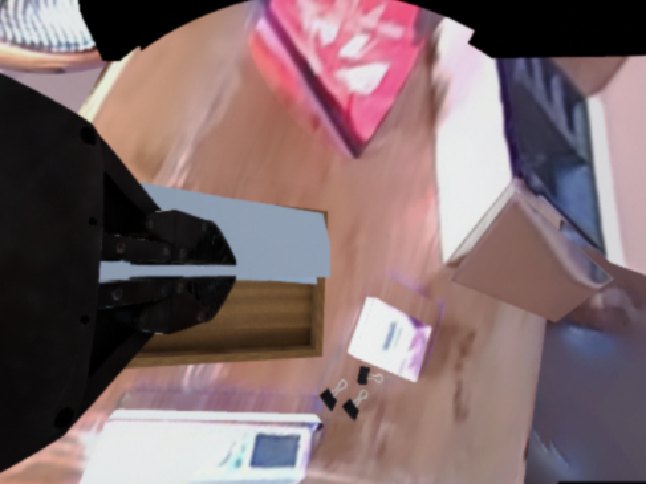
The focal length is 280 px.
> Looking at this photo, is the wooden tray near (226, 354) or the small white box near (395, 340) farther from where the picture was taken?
Farther: the small white box
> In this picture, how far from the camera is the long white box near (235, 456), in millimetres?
Its depth is about 267 mm.
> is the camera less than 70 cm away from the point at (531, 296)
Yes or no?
Yes
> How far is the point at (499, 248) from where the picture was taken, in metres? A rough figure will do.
I'd estimate 0.41 m.
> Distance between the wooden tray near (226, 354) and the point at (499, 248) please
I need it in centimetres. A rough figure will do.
Straight line: 39 cm.
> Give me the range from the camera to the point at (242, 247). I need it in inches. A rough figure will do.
Estimated at 8 in.
